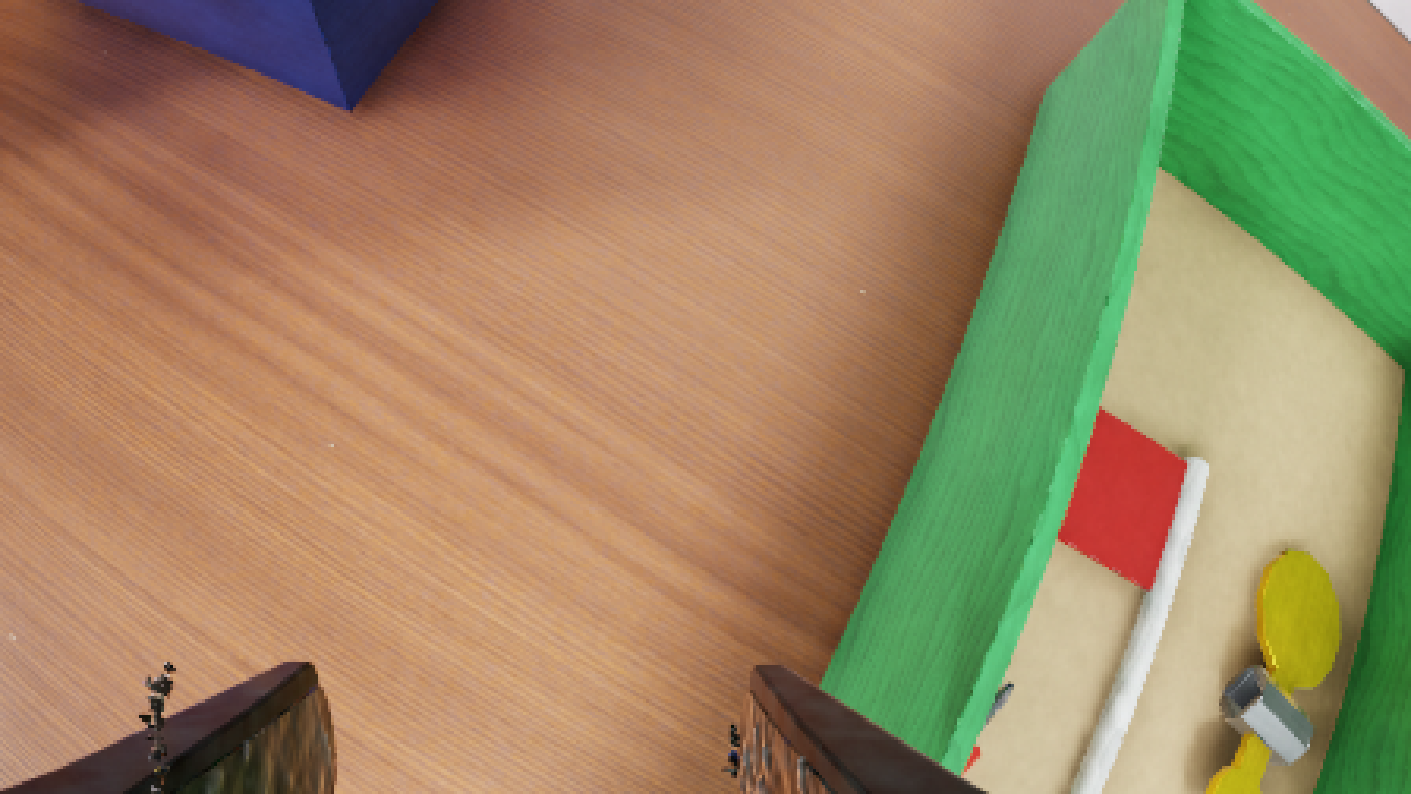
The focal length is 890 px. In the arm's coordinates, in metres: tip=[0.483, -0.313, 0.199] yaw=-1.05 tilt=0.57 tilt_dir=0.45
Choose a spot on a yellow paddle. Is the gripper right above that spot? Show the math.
Yellow paddle: pixel (1305, 650)
Spot straight below the gripper: (540, 659)
Offset right in the image: about 0.238 m
Offset up in the image: about -0.009 m
Image right, in the arm's axes = (cos(yaw), sin(yaw)) = (cos(-1.05), sin(-1.05)) = (0.498, -0.867)
Image up, in the arm's axes = (-sin(yaw), cos(yaw)) = (0.867, 0.498)
Move = offset right * image right + offset up * image up = 0.238 * (0.498, -0.867) + (-0.009) * (0.867, 0.498) = (0.111, -0.211) m
New position = tip + move = (0.483, -0.313) + (0.111, -0.211) = (0.594, -0.524) m
Distance to move = sqrt(0.111^2 + (-0.211)^2) = 0.238 m
Lined up (within 0.02 m)? 0.238 >= 0.02, so no
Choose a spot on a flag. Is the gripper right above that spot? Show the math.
Flag: pixel (1122, 499)
Spot straight below the gripper: (540, 659)
Offset right in the image: about 0.164 m
Offset up in the image: about 0.040 m
Image right, in the arm's axes = (cos(yaw), sin(yaw)) = (cos(-1.05), sin(-1.05)) = (0.498, -0.867)
Image up, in the arm's axes = (-sin(yaw), cos(yaw)) = (0.867, 0.498)
Move = offset right * image right + offset up * image up = 0.164 * (0.498, -0.867) + 0.040 * (0.867, 0.498) = (0.116, -0.122) m
New position = tip + move = (0.483, -0.313) + (0.116, -0.122) = (0.599, -0.435) m
Distance to move = sqrt(0.116^2 + (-0.122)^2) = 0.168 m
Lined up (within 0.02 m)? 0.168 >= 0.02, so no
